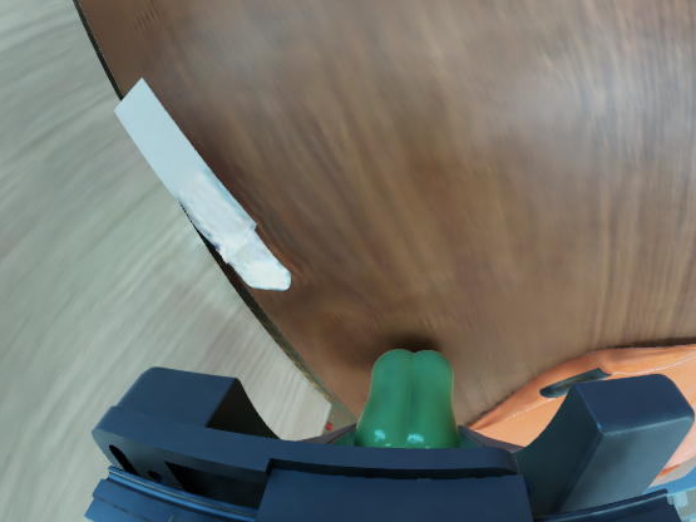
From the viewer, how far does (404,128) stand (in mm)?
103

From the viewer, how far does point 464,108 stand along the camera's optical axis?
0.095m

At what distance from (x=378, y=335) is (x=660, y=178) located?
13.7cm

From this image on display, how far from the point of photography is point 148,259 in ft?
0.410

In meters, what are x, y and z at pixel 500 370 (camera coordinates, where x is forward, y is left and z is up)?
(0.169, -0.078, -0.057)

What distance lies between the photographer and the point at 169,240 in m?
0.135

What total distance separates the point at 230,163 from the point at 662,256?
171 millimetres

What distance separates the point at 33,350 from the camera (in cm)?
8.0

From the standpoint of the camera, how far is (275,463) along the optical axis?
3.7cm

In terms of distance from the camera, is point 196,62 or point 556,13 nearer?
point 556,13

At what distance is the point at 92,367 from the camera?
3.84 inches

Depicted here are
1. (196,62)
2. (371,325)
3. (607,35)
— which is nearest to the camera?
(607,35)

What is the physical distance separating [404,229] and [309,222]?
35 millimetres

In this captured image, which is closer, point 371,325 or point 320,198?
point 320,198

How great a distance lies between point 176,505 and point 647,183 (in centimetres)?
14.8

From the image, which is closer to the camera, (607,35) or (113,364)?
(607,35)

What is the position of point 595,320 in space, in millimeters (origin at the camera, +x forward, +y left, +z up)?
(134, -110, -27)

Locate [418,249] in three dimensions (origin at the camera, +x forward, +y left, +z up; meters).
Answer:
(0.131, -0.026, 0.004)

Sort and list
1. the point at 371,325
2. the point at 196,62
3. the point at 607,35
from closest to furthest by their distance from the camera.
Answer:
the point at 607,35
the point at 196,62
the point at 371,325

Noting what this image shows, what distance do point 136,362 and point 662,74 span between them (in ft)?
0.647

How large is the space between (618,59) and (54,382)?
0.194 meters

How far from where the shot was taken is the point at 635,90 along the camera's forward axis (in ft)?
0.245

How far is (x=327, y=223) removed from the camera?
13.2 centimetres
